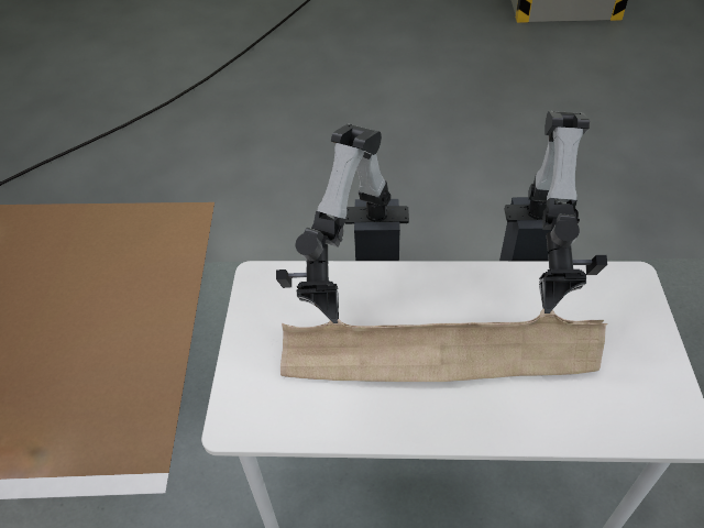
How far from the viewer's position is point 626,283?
179.3 cm

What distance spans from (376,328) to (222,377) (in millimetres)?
414

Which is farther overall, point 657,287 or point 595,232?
point 595,232

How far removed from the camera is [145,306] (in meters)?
2.807

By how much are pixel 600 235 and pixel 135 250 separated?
7.122 feet

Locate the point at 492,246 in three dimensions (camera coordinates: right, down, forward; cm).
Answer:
(64.7, -7.9, 296.8)

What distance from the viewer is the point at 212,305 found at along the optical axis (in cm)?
280.2

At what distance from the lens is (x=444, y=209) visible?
3142 millimetres

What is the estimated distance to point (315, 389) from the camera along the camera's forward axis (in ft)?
5.252

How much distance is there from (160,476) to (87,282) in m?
1.051

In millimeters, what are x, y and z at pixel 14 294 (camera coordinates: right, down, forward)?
(-1508, 135, 2880)

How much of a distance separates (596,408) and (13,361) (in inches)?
89.01

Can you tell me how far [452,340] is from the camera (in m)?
1.577

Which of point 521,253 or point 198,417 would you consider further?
point 198,417

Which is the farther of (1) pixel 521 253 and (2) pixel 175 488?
(2) pixel 175 488

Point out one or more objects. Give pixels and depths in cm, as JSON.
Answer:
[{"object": "long tan towel", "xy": [395, 359], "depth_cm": 158.8}]

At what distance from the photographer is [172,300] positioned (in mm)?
2821

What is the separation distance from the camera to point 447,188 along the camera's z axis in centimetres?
324.0
